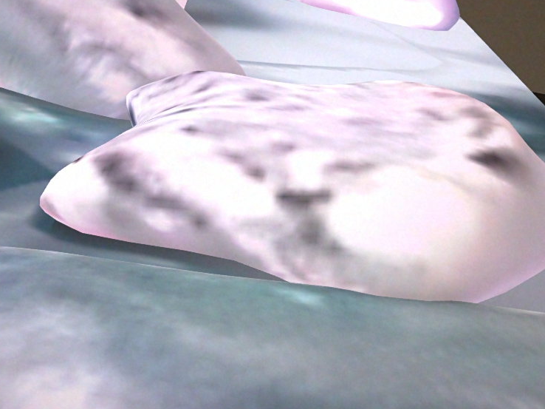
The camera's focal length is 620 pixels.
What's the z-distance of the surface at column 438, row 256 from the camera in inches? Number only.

11.3

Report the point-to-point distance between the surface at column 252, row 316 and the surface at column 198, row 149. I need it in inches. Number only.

4.2

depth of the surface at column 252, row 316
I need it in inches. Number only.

9.7

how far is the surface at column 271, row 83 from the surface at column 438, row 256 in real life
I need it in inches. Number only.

6.8

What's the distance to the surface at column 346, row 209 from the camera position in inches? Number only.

11.6

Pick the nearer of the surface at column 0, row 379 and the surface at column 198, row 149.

surface at column 0, row 379

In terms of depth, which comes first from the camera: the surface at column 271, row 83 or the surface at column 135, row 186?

surface at column 135, row 186

